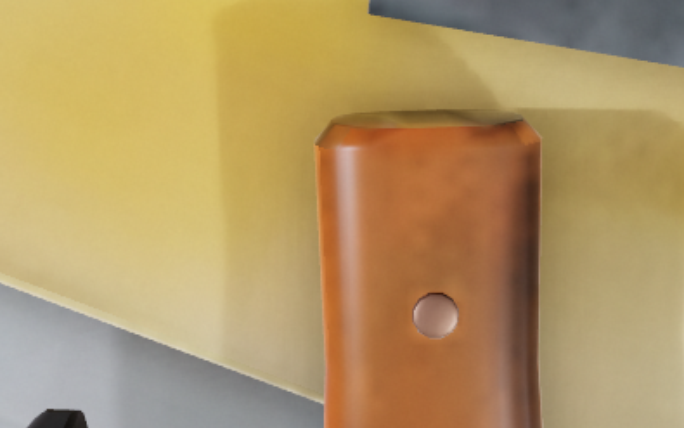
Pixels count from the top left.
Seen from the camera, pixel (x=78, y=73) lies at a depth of 17.5 centimetres.
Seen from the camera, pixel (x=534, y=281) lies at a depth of 16.4 centimetres.
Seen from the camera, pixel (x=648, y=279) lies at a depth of 17.9 centimetres.
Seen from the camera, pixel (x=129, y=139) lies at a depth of 17.6 centimetres.
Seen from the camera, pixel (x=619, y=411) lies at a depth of 18.3 centimetres.
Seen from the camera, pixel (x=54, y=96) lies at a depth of 17.5 centimetres.
